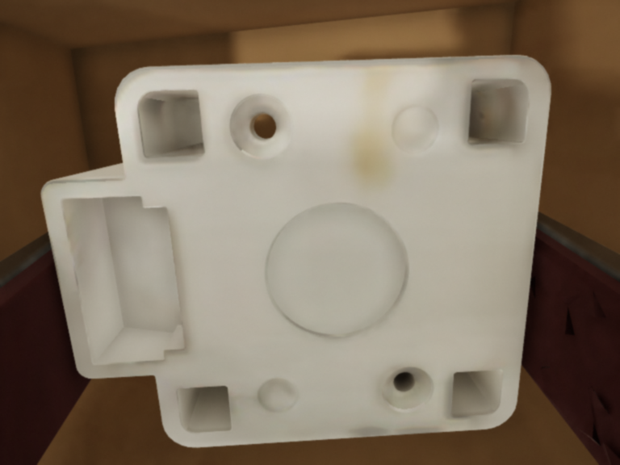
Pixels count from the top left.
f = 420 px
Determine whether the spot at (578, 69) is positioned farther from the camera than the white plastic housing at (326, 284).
Yes

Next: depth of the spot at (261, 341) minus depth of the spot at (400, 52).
-9.0 cm

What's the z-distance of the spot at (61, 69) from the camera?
13.2 cm

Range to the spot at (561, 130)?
13.0 cm

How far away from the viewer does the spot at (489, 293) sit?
6.2 cm

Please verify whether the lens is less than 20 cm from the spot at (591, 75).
Yes

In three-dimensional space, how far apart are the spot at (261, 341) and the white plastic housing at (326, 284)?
1.3 cm

